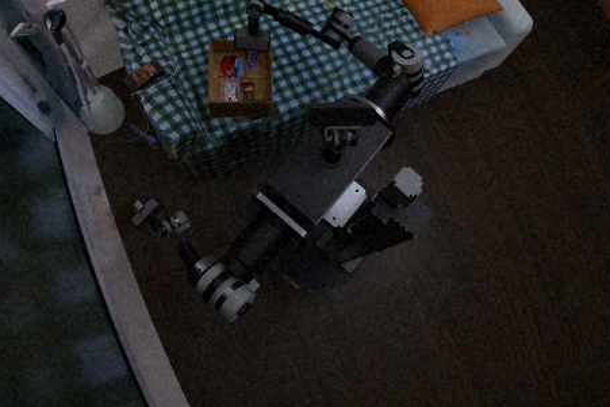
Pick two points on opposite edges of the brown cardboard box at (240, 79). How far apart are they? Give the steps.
Physical size ≈ 28.3 cm
Opposite edges: (208, 79), (272, 79)
Size in the image = 272 - 208 = 64 px
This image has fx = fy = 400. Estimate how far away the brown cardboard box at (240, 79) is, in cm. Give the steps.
Distance = focal length * physical size / size in the image = 400 * 28.3 / 64 = 176.9 cm
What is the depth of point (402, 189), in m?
0.79
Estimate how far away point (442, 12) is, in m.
1.67
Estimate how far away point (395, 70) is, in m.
1.10
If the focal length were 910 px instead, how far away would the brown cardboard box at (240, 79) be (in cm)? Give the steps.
Distance = focal length * physical size / size in the image = 910 * 28.3 / 64 = 402.4 cm
